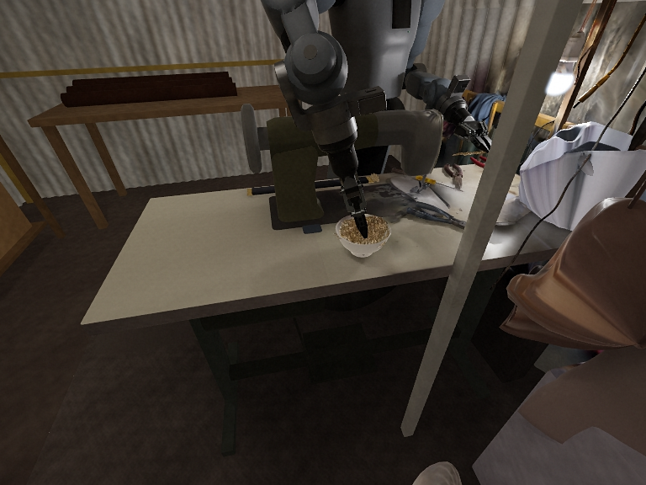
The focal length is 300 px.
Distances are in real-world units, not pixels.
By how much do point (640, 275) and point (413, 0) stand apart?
843 millimetres

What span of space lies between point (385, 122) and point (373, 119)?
0.029 metres

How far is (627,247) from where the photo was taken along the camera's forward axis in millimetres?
401

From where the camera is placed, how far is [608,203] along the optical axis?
1.445ft

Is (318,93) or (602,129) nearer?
(318,93)

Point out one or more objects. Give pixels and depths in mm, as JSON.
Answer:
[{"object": "white container", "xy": [362, 250], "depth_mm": 596}]

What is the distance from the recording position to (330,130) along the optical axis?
46.9 centimetres

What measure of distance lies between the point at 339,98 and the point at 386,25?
493 mm

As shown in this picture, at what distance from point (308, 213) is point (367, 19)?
0.540 metres

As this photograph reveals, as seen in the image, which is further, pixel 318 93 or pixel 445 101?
pixel 445 101

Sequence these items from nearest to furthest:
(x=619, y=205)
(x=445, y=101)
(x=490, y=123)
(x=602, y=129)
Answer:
(x=619, y=205) < (x=602, y=129) < (x=445, y=101) < (x=490, y=123)

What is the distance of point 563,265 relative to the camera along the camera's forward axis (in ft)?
1.462

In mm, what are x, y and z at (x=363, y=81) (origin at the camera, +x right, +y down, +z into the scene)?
(123, -485, 900)

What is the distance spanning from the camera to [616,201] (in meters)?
0.434

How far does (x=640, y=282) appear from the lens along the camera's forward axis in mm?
392

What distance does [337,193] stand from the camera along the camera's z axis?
87.6 centimetres

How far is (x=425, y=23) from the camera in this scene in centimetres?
98.9

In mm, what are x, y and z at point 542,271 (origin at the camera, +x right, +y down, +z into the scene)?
(369, 49, 503)
